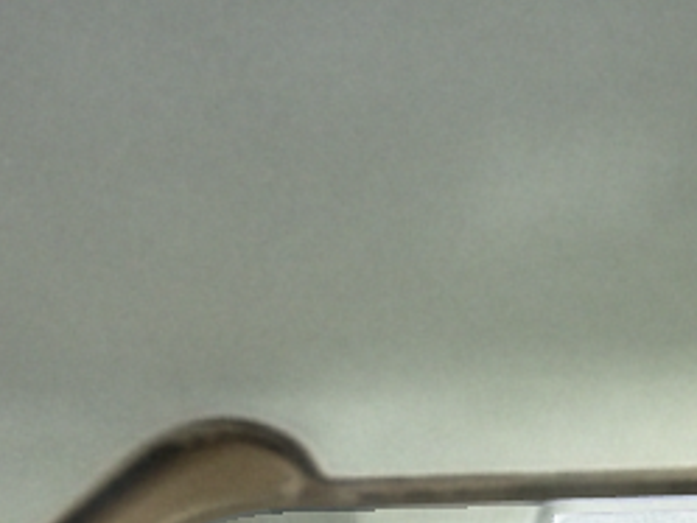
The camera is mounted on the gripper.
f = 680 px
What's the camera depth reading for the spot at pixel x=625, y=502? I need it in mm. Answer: approximately 94mm
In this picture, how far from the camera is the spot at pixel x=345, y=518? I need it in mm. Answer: approximately 91mm
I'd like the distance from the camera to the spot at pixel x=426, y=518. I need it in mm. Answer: approximately 93mm
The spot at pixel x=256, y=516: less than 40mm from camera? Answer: nope
